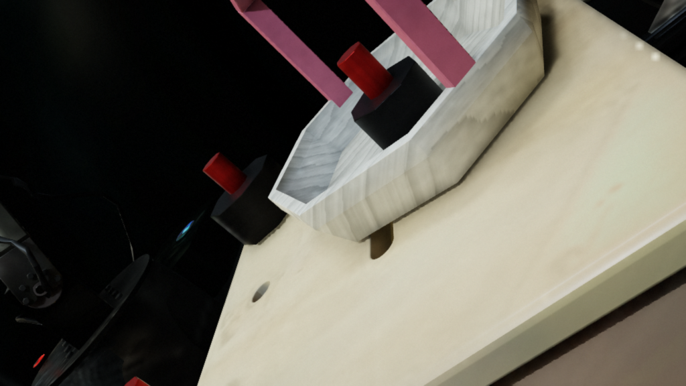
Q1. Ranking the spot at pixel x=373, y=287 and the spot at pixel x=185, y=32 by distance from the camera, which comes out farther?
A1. The spot at pixel x=185, y=32.

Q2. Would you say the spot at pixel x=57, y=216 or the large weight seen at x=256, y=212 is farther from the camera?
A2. The spot at pixel x=57, y=216.

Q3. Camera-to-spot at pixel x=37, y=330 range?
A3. Approx. 638 millimetres.

